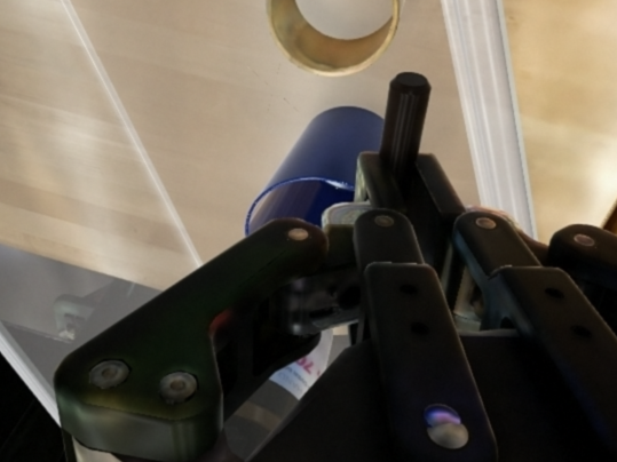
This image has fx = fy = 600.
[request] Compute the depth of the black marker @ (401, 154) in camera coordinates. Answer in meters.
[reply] 0.153
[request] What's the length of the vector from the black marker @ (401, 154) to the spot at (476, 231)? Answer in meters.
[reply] 0.037
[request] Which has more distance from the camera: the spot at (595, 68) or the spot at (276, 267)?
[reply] spot at (595, 68)
